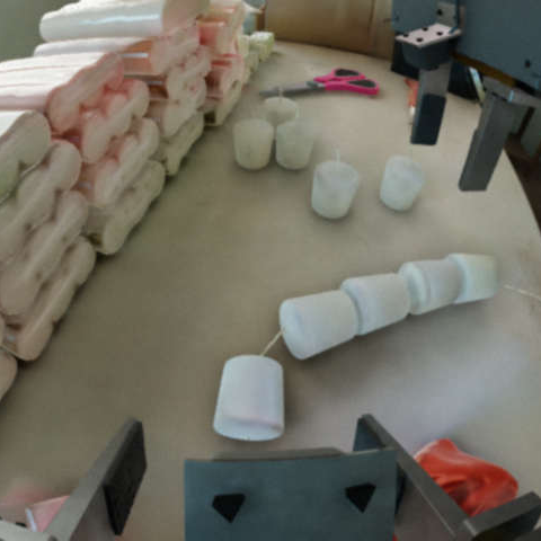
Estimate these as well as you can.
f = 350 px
The distance separating the spot at pixel (349, 310) from the fingertips is 4 inches.
The approach depth from the fingertips to the spot at pixel (26, 219) is about 3 inches.
Relative to the end effector, the spot at pixel (26, 219) falls on the left.
The lateral and vertical move bringing the gripper in line with the spot at pixel (91, 258) is 5 inches left and 3 inches up.
Looking down the gripper's axis, the fingertips are behind the spot at pixel (91, 258) by 5 inches.
